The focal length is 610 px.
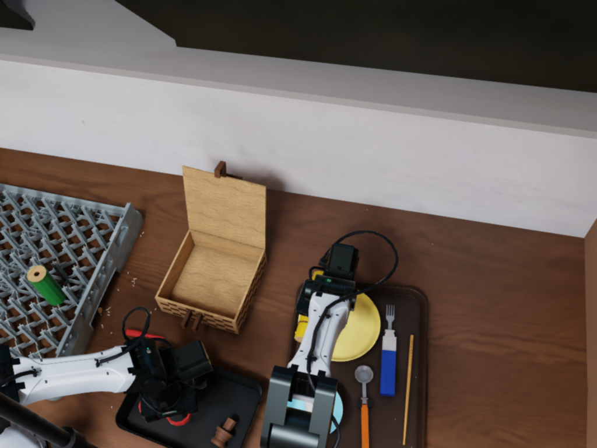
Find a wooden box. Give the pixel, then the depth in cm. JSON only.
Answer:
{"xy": [197, 280], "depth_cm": 145.0}

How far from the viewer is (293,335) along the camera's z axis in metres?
1.354

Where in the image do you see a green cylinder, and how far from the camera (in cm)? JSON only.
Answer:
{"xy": [41, 279], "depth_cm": 131.3}

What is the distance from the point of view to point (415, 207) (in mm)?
1524

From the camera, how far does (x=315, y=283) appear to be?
3.313 feet

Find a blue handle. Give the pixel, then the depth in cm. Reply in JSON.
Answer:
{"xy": [387, 391], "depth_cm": 127.7}

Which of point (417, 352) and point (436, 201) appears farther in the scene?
point (436, 201)

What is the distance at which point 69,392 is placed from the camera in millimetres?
926

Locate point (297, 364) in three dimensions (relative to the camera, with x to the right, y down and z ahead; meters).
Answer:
(-0.002, 0.197, 0.853)

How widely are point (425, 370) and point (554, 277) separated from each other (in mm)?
400

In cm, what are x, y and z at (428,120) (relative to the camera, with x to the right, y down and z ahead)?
(27.0, -21.4, 125.9)

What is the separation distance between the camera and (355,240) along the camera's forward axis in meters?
1.500

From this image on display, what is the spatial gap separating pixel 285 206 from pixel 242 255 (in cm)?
18.4

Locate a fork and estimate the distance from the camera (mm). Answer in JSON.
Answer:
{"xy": [391, 346], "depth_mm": 1332}

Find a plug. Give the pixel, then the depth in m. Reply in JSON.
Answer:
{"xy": [220, 436], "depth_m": 1.224}

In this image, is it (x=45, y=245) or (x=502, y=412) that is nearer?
(x=502, y=412)

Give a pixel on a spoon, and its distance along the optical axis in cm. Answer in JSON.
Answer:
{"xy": [364, 378], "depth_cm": 130.5}

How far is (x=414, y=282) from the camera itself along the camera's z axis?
1433 mm

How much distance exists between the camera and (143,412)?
113.2 cm

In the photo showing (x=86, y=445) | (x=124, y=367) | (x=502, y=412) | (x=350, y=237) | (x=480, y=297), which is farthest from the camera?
(x=350, y=237)

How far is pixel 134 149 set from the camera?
1569 millimetres

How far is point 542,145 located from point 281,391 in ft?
2.551

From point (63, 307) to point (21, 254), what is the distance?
0.722 feet
